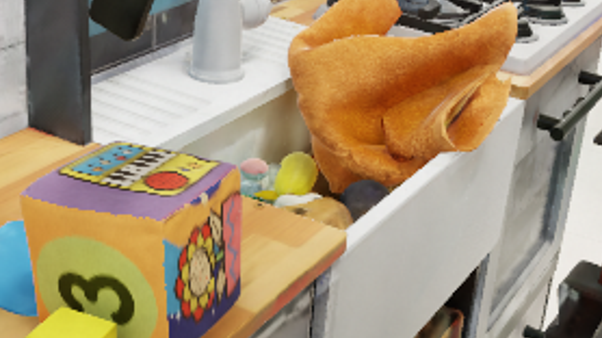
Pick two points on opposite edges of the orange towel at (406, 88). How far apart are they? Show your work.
Real size ≈ 17.1 cm
Opposite edges: (294, 88), (510, 88)
Apparent size = 510 - 294 = 216 px
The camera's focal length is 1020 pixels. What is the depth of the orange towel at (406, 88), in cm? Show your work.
Distance from the camera = focal length · real size / apparent size = 1020 · 17.1 / 216 = 80.8 cm
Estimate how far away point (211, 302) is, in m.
0.50
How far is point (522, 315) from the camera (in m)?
1.21
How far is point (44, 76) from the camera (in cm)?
68.5
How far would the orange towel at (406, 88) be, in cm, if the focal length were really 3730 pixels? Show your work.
Distance from the camera = focal length · real size / apparent size = 3730 · 17.1 / 216 = 295.3 cm
